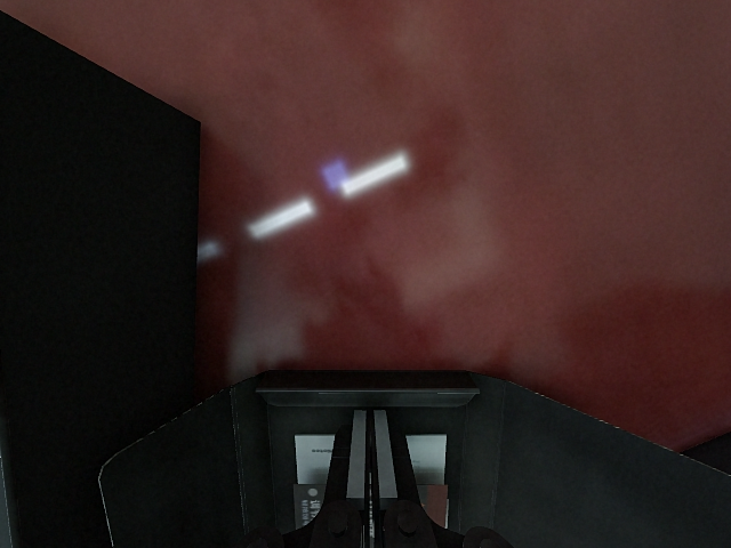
In this picture, how far from the camera is point 659,324?
A: 21.5 cm
B: 10.6 cm
Answer: B
Can you tell how far point 530,476 is from the camera?
A: 6.8 cm
B: 9.9 cm
Answer: B
Point 408,496 or point 141,78: which one is nearer the camera?
A: point 408,496
B: point 141,78
Answer: A
How far do you reckon point 530,476 is from point 659,324?
A: 3.5 cm
B: 8.7 cm
C: 5.6 cm
D: 13.7 cm
Answer: B
Quick one: depth of point 237,159?
A: 19.4 cm
B: 2.4 cm
C: 4.8 cm
D: 9.6 cm
Answer: D
What distance separates point 677,168 from the camera?
A: 6.8 cm
B: 3.4 cm
C: 4.8 cm
D: 9.6 cm
Answer: D
